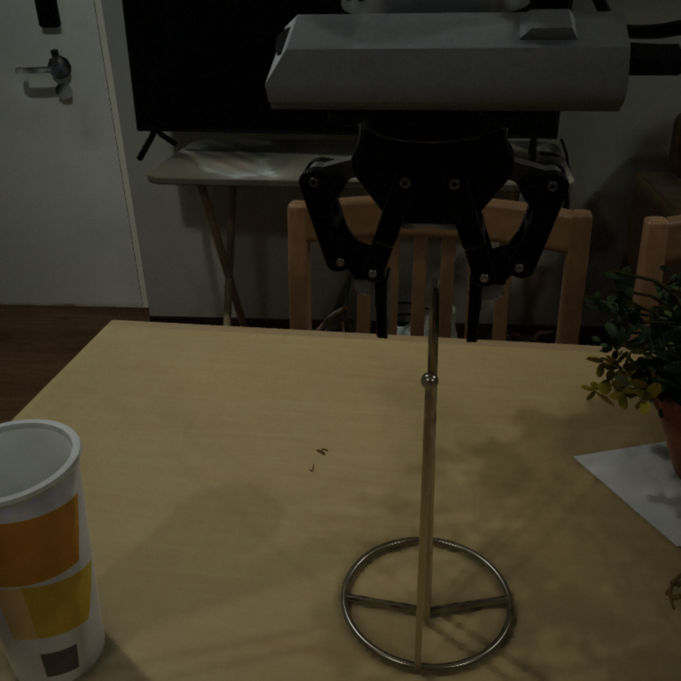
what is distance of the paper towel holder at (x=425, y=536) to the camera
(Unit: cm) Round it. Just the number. 47
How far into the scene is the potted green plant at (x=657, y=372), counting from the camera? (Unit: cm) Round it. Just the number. 65
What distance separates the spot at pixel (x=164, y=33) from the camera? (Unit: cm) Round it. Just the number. 194
